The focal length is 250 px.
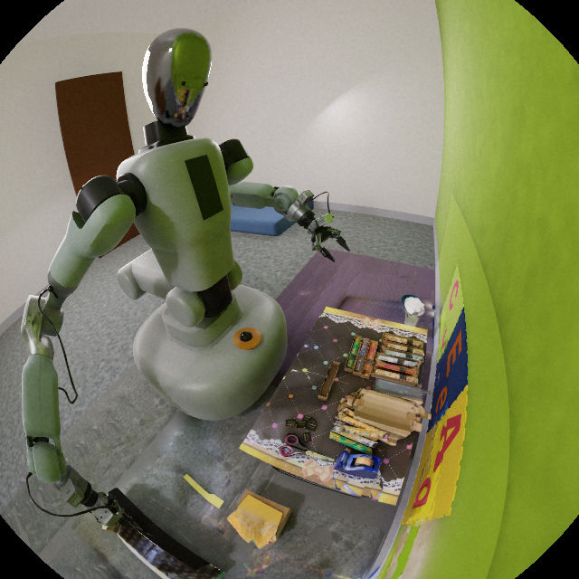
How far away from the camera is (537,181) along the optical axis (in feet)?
0.802

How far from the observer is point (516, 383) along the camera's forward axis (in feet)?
0.818

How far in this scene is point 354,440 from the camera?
0.510m

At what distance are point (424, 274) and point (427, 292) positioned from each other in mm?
202

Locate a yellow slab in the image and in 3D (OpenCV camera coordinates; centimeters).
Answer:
(251,526), at (-9.8, 62.0, 44.8)

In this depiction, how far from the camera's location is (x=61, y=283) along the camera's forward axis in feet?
1.252

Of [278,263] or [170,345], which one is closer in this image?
[170,345]

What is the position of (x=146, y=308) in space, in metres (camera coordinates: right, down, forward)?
(-0.897, 0.122, 1.404)

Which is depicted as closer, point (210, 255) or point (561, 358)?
point (561, 358)

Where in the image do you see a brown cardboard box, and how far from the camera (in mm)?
[325,392], 640 mm

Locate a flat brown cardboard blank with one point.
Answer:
(374, 414)

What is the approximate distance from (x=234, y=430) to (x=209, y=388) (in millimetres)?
249

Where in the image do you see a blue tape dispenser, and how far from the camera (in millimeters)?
(346, 467), 442 millimeters

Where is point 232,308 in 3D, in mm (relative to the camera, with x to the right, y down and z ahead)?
(-189, 65, 829)

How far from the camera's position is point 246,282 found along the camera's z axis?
1549 mm

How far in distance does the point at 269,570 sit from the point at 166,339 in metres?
0.820

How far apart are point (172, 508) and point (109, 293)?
5.261 feet

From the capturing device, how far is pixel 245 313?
0.884 m

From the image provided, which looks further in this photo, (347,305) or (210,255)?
(347,305)

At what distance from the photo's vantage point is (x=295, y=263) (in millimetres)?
1691

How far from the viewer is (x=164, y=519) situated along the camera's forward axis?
491 millimetres
